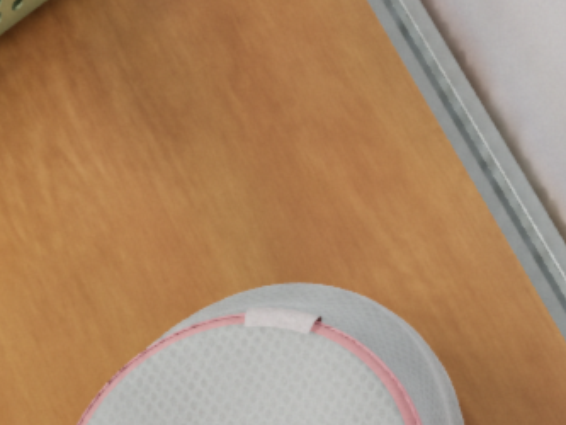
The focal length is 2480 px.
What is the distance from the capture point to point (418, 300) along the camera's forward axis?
47.59 inches

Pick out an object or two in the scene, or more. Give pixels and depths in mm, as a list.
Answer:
- light grey laundry bag [252,420]: 1020 mm

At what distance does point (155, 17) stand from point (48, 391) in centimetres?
23.4

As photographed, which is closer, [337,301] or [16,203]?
[337,301]

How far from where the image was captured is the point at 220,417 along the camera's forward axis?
102.3 centimetres

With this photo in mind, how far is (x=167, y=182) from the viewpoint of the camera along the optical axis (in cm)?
124.2

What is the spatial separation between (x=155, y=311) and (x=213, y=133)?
0.112m

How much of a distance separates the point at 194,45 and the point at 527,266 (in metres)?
0.211

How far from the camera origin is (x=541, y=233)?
1.247 meters

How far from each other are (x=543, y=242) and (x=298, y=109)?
0.143 metres

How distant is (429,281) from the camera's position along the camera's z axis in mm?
1215

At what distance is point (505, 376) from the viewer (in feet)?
3.890

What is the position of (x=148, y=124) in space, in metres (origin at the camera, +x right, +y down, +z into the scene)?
(-0.068, -0.044, 1.262)

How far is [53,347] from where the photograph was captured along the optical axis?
3.879 ft

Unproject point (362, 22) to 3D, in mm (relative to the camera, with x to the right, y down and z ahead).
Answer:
(42, -100, 1309)

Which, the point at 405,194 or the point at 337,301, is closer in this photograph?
the point at 337,301

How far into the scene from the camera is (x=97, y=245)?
1218mm
